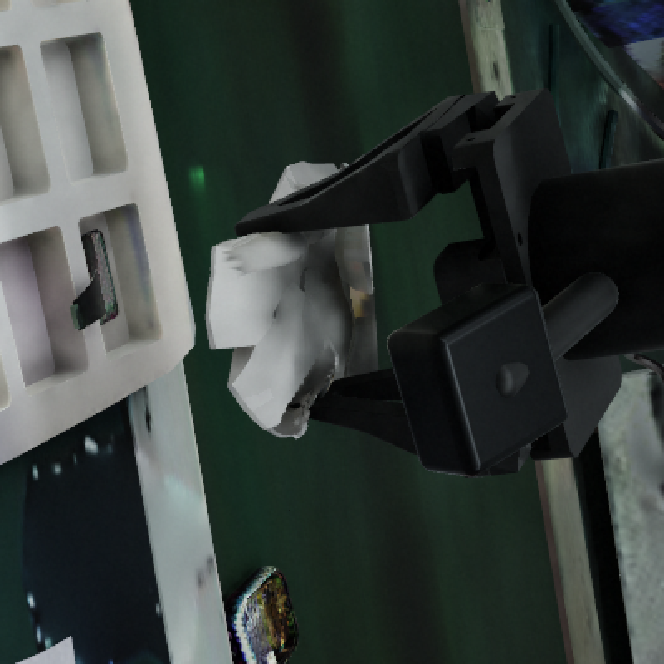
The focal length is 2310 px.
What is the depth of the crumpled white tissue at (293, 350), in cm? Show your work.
Actual span ≈ 6.7 cm
Edge pixels: (284, 234), (300, 437)
Span in pixels = √((300 - 284)² + (437 - 234)²) = 204 px
Depth = focal length · actual span / span in pixels = 2310 · 6.7 / 204 = 75.9 cm
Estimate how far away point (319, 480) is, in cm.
102.2
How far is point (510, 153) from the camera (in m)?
0.683
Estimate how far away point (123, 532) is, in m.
0.854
